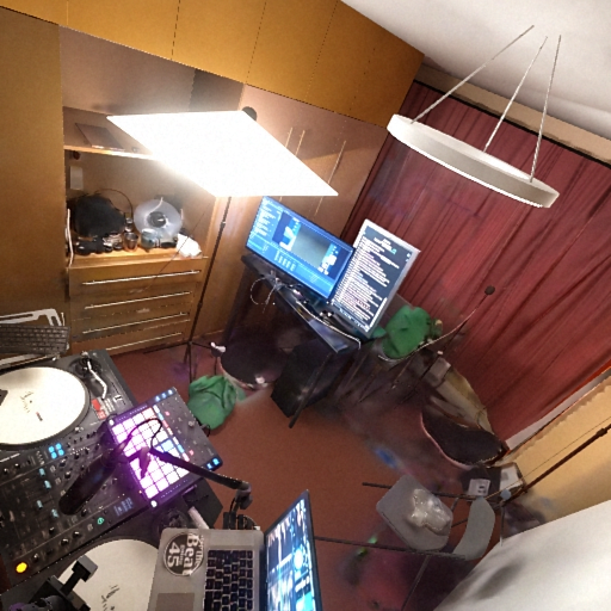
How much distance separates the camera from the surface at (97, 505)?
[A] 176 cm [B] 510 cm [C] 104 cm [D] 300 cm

C

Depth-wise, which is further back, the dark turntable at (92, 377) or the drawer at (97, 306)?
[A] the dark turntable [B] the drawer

B

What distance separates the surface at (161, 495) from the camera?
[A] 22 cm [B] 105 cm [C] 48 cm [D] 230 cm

B

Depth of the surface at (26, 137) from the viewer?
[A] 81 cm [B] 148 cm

B

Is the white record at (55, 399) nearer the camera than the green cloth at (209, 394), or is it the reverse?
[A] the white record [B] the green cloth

A

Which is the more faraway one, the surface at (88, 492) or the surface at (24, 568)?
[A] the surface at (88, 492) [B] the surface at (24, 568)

B

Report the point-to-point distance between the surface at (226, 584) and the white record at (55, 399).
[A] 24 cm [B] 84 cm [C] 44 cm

B

